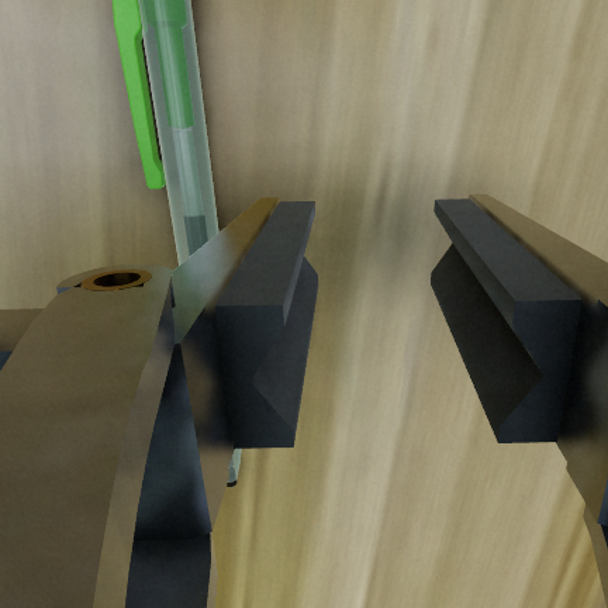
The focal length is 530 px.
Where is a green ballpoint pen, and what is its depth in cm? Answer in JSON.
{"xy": [168, 64], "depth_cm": 11.2}
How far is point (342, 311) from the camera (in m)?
0.159
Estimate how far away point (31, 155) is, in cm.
12.2
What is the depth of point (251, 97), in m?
0.129
